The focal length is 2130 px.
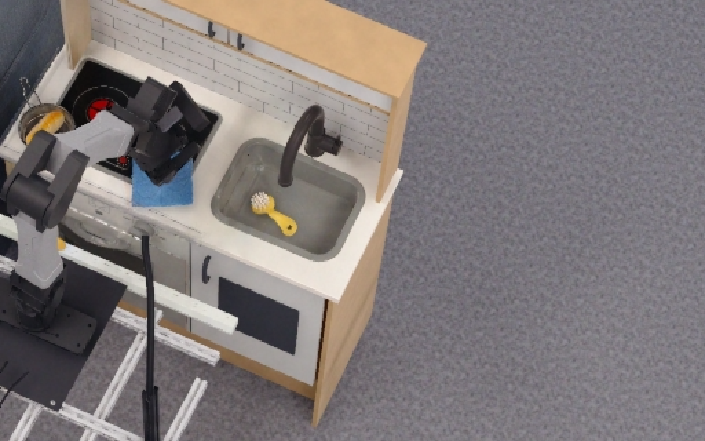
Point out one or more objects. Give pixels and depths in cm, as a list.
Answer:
- yellow brush (265,200): 378.0 cm

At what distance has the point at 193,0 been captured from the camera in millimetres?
3405

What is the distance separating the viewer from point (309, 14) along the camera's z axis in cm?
340.8

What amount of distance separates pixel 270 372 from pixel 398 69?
1049mm

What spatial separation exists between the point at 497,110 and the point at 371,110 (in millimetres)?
986

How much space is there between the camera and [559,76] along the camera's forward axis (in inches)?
182.72

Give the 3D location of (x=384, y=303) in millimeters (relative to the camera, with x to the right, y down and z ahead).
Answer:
(66, 171, 4369)

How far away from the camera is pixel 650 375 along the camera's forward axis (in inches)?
170.75

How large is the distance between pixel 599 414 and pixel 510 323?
0.860 feet

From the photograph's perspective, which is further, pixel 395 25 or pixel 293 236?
pixel 395 25

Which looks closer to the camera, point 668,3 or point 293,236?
point 293,236

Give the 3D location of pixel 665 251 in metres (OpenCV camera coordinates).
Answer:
(0.657, 0.065, 4.467)

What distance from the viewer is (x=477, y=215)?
447.5cm

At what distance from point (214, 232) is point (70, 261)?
0.253 meters

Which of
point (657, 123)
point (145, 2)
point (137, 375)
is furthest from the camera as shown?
point (657, 123)

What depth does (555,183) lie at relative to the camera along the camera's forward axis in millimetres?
4521

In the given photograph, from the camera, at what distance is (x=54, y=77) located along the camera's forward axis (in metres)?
3.820

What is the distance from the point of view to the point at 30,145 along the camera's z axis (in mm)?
3248
